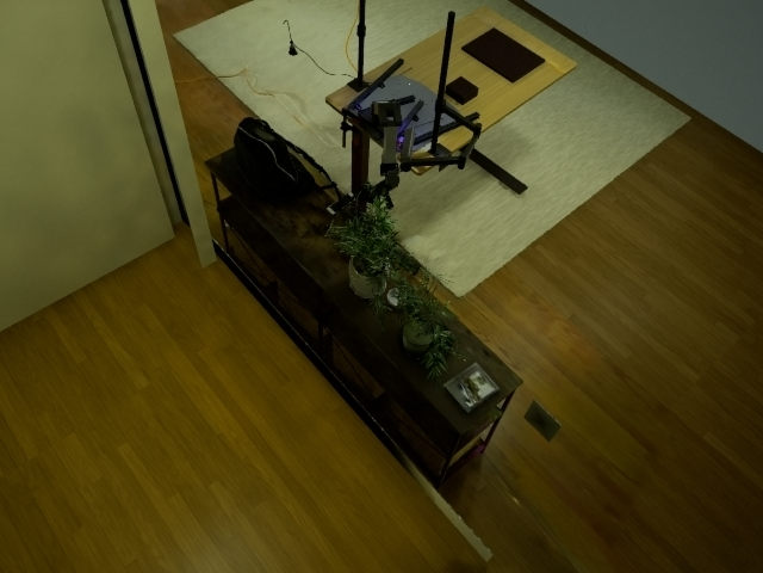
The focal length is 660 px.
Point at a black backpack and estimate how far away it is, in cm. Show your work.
Position in the image: (270, 166)
Edge pixels: (262, 197), (299, 148)
Size in the image = sqrt((299 - 262)^2 + (197 - 148)^2) = 61 px
Real size: about 28.4 cm
Distance = focal length * real size / size in the image = 660 * 28.4 / 61 = 307.3 cm
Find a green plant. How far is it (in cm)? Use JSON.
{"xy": [364, 277], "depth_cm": 267.3}
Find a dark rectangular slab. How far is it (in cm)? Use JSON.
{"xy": [512, 62], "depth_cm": 351.0}
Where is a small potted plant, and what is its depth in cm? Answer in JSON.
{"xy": [419, 343], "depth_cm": 259.3}
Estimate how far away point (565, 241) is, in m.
4.054
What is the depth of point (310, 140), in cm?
441.7
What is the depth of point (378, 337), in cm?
270.3
